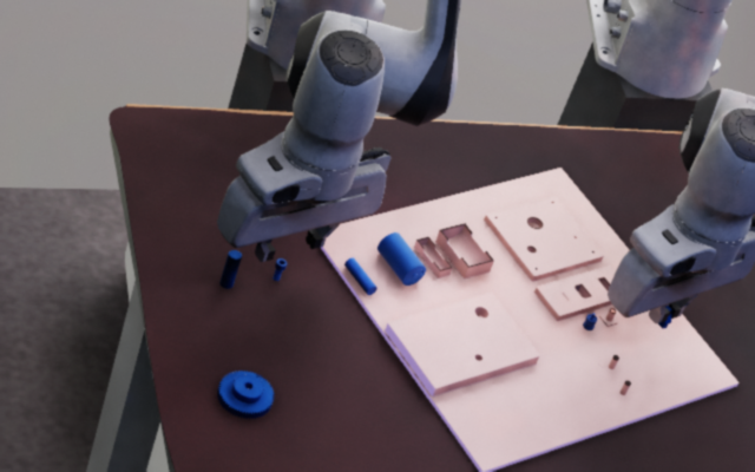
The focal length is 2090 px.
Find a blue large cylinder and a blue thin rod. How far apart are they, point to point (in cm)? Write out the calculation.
Blue large cylinder: at (411, 266), depth ≈ 245.4 cm
Blue thin rod: at (353, 262), depth ≈ 245.7 cm
Offset in the image plane ≈ 6.8 cm
Depth offset = 245.7 − 245.4 = 0.3 cm
Distance = √(offset in the image plane² + depth offset²) = √(6.8² + 0.3²) = 6.8 cm
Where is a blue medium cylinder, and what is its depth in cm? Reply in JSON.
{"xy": [230, 266], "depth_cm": 237.9}
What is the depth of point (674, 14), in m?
2.798
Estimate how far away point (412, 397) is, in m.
2.360
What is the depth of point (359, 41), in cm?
220.6
